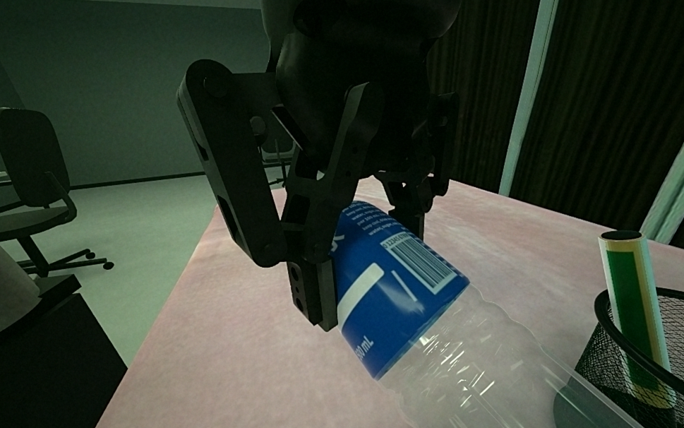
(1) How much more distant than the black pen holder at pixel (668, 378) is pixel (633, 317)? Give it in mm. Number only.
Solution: 27
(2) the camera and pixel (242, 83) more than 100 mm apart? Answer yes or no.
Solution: No
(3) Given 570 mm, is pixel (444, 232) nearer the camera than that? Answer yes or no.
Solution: Yes
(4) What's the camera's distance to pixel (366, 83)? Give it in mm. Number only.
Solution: 77
